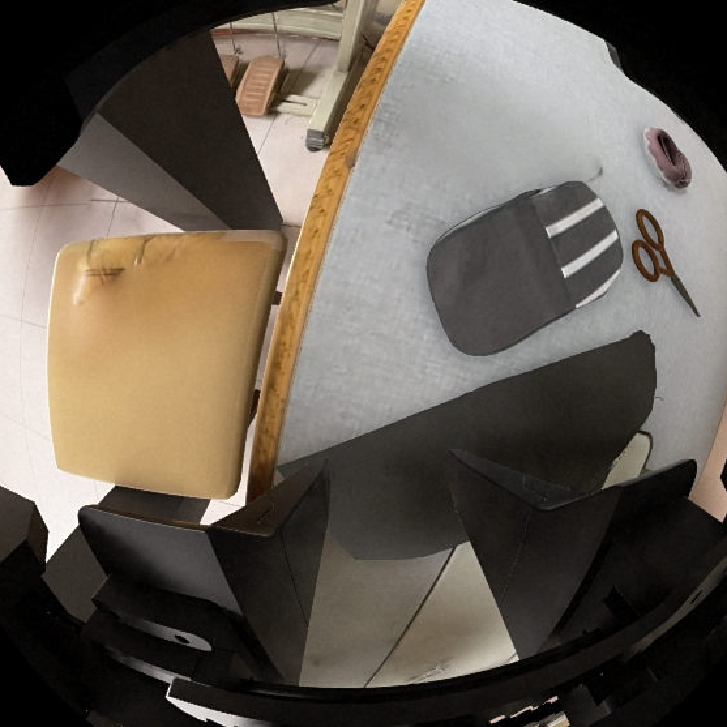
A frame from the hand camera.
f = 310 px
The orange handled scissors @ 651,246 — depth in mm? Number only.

146

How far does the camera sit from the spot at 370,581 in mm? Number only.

162

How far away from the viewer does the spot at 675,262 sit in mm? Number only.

158

